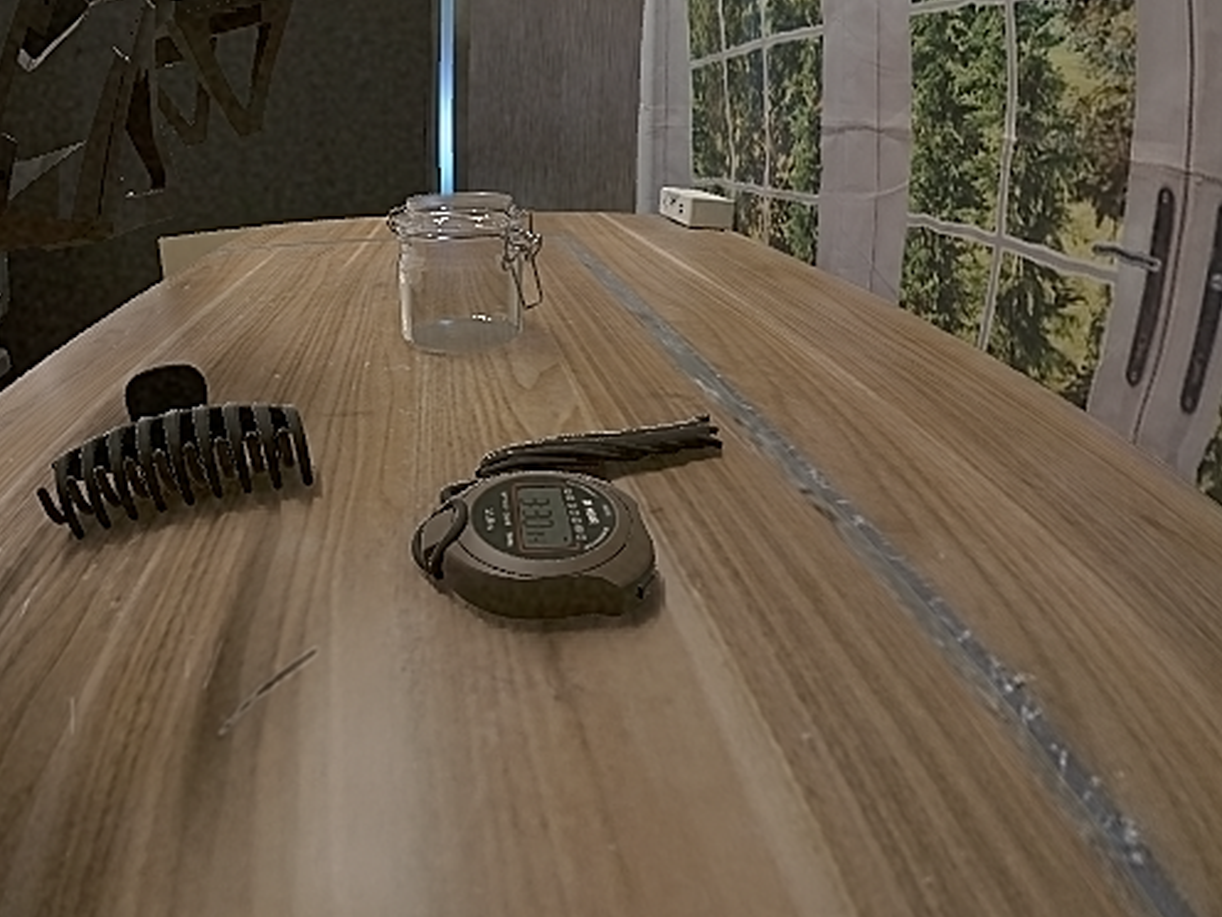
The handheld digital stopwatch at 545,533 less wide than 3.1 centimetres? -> No
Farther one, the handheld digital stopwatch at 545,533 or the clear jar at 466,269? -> The clear jar
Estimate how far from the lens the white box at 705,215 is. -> 83.7 centimetres
